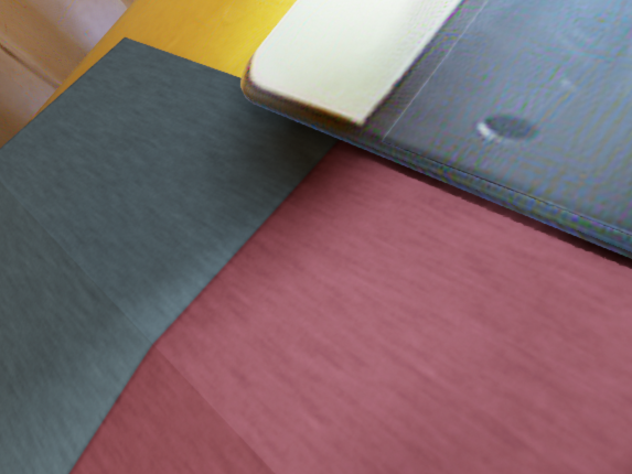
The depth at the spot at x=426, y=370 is 10 cm.
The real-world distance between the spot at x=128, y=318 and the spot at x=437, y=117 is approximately 8 cm.
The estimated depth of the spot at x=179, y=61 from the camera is 20 cm.
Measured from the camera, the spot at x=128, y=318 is 14 cm away.
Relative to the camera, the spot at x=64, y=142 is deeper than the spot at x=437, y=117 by 8 cm.
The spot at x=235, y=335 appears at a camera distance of 12 cm.
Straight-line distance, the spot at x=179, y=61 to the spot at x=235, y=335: 12 cm.
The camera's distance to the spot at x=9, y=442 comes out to 14 cm.
